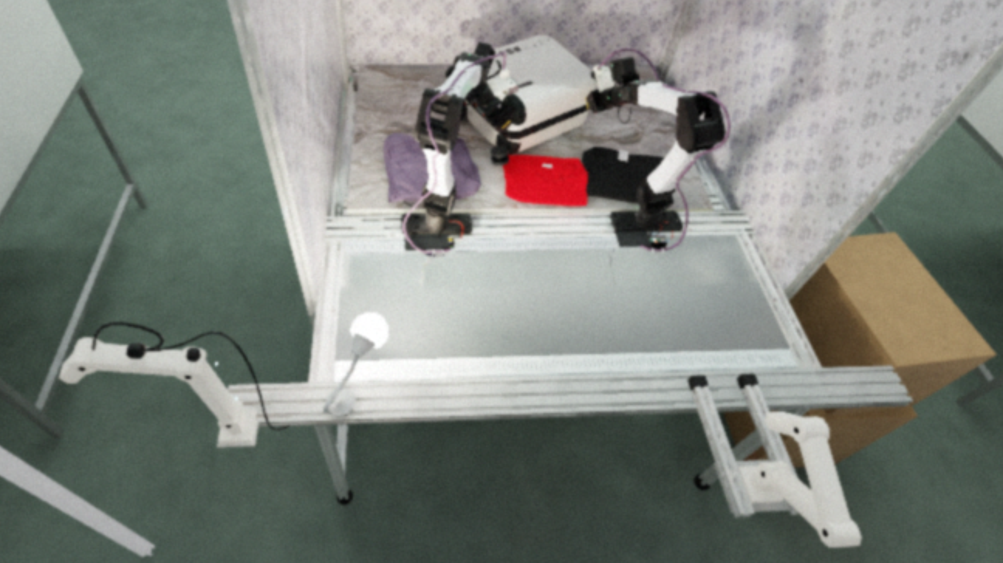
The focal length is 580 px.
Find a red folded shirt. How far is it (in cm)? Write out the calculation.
Location: (519, 172)
Opposite edges: (504, 177), (586, 183)
Apparent size = sqrt((586 - 504)**2 + (183 - 177)**2) = 82 px
Physical size ~ 24.9 cm
Distance = focal length * physical size / apparent size = 580 * 24.9 / 82 = 176.1 cm
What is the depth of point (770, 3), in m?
1.61
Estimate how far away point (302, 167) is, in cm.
129.1
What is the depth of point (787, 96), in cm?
154.5
